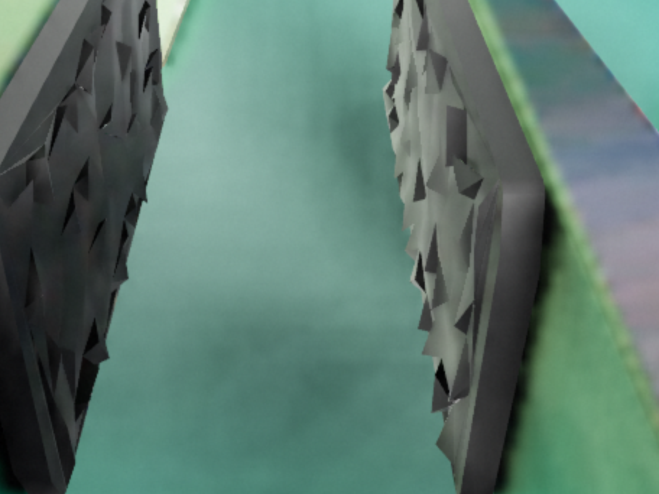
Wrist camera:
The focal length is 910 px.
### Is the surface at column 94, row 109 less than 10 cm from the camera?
yes

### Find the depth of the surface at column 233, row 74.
roughly 14.4 cm

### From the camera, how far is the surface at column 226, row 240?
roughly 14.7 cm

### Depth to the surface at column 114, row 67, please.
roughly 6.8 cm

